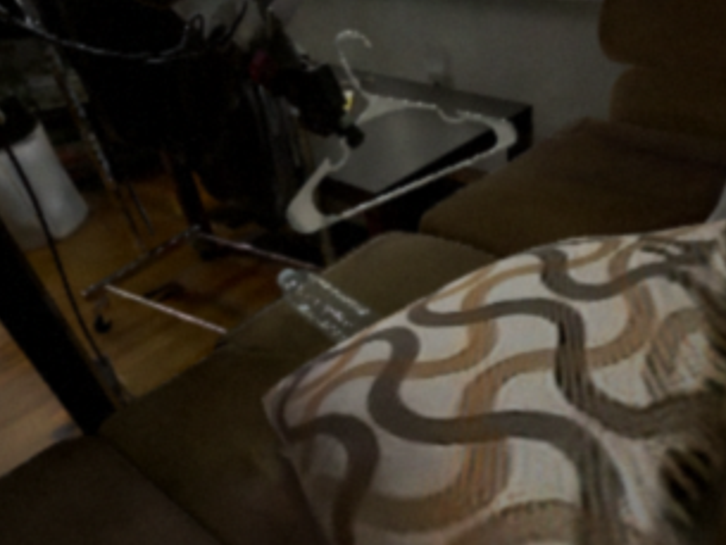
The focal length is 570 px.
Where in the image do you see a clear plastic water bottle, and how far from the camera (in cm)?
(320, 301), 74.4 cm

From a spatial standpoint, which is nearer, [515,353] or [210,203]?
[515,353]

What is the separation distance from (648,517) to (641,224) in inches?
28.78

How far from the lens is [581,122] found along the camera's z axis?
4.253 feet

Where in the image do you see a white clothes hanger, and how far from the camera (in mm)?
(298, 220), 754 mm

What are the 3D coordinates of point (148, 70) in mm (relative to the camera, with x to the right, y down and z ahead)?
(-333, -330, 1056)

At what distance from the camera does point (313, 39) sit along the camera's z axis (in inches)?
97.35

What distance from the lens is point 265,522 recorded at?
578mm

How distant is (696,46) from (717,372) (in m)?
1.055

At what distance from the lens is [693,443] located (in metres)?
0.273

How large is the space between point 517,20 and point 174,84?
46.59 inches

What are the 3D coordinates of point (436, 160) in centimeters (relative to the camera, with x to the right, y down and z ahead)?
(17.1, -23.1, 119.9)

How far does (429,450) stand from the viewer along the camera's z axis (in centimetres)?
36.0

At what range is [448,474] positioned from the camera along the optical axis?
33.3 cm

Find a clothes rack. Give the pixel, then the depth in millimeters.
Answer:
(55, 67), 1443 millimeters

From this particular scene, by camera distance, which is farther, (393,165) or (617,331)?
(393,165)

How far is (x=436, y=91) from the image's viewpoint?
1.557m

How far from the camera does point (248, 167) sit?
1.085 m

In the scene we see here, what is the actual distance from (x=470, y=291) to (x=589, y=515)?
0.292 m
